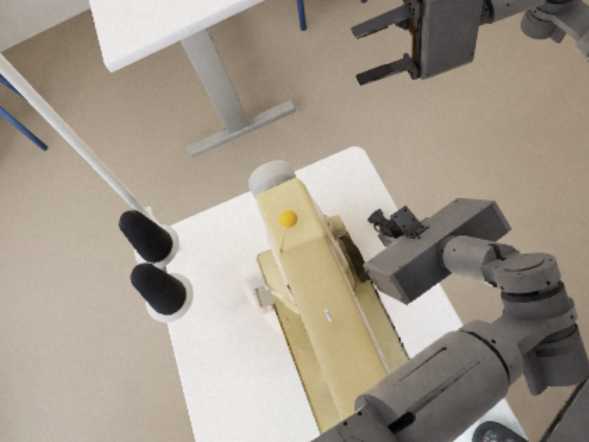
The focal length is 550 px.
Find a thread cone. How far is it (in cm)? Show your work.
Location: (163, 287)
Opposite edges: (145, 300), (170, 274)
Span in pixels = sqrt((170 - 145)^2 + (300 - 274)^2) = 36 px
True span: about 5.6 cm
Distance from the camera = focal length * true span / span in pixels = 550 * 5.6 / 36 = 85.6 cm
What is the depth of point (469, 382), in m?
0.446
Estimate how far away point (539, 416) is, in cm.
139.4
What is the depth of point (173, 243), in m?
0.958
